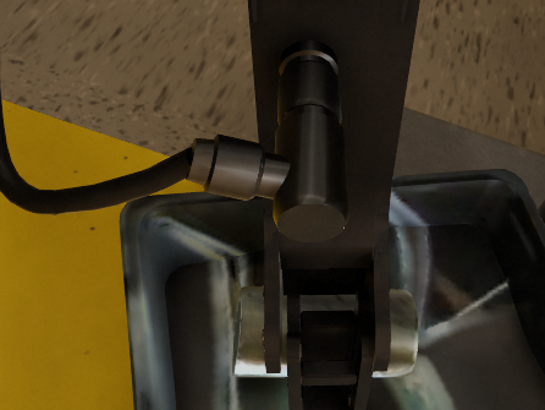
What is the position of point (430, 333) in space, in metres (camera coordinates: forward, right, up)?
(0.262, 0.059, -0.048)

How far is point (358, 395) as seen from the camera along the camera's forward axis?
0.160 metres

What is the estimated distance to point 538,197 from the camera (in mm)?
815

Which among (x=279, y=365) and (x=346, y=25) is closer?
(x=346, y=25)

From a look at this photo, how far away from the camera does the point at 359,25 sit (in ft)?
0.336

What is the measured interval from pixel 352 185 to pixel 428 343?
0.144 meters

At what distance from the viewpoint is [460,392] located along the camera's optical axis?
0.253 metres

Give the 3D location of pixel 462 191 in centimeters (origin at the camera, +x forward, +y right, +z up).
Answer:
(28.6, 7.9, 0.5)

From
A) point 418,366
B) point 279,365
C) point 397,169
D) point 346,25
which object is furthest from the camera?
point 397,169

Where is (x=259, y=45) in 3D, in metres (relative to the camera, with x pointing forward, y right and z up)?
(0.106, -0.002, 0.024)

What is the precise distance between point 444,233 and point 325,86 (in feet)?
0.681

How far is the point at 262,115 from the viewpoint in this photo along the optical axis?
119 mm

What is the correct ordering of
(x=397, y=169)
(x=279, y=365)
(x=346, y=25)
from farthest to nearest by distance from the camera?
(x=397, y=169)
(x=279, y=365)
(x=346, y=25)

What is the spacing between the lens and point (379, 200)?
0.137 m

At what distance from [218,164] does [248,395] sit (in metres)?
0.173

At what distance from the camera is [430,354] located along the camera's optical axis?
25.8 centimetres

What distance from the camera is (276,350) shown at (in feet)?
0.462

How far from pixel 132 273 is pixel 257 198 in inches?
2.12

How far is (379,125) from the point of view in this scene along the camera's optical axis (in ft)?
0.394

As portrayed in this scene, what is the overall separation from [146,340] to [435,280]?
118 millimetres

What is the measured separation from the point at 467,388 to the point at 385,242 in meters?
0.136

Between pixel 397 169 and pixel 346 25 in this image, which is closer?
pixel 346 25
